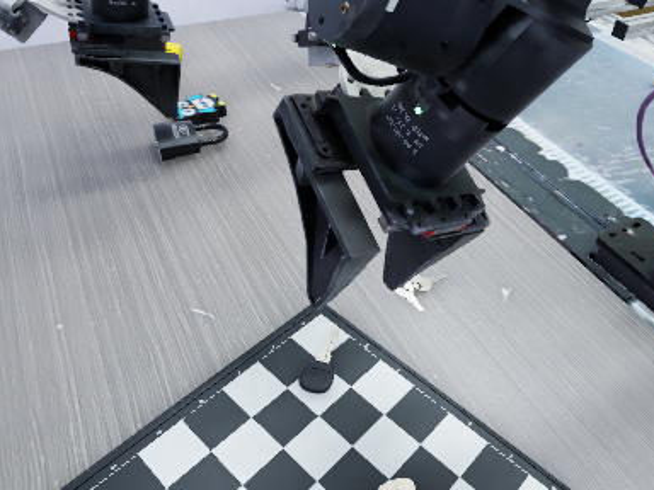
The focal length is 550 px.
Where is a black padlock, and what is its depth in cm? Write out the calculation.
Location: (171, 133)
Edge pixels: (157, 143), (224, 126)
Size in pixels = sqrt((224 - 157)**2 + (143 - 126)**2) = 69 px
Actual size ~ 8.9 cm
Depth = focal length * actual size / size in pixels = 550 * 8.9 / 69 = 70.9 cm
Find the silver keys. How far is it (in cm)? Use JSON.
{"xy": [419, 286], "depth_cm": 54.7}
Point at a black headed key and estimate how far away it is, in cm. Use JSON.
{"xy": [315, 373], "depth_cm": 44.1}
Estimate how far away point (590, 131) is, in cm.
78.9
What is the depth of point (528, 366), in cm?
49.0
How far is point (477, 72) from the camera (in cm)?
24.6
